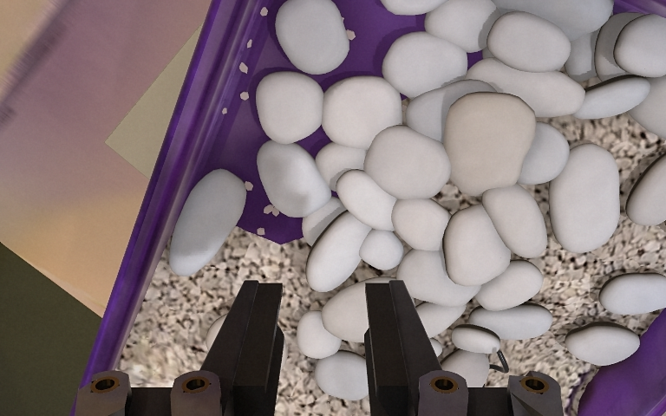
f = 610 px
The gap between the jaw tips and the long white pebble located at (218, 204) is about 76 millimetres.
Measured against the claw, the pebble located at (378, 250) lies right.
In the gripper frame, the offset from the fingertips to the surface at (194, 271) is 55 millimetres to the left, 13 millimetres down and 59 millimetres forward.
